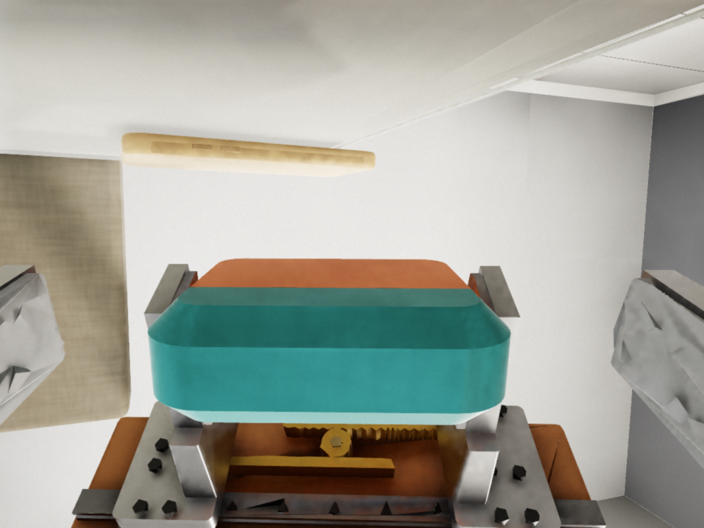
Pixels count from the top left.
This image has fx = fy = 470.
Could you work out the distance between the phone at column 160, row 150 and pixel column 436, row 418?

Around 21.8 cm.

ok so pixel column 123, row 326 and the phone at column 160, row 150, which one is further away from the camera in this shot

The more distant is pixel column 123, row 326.

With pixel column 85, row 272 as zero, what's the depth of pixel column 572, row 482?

My estimate is -23.2 cm.

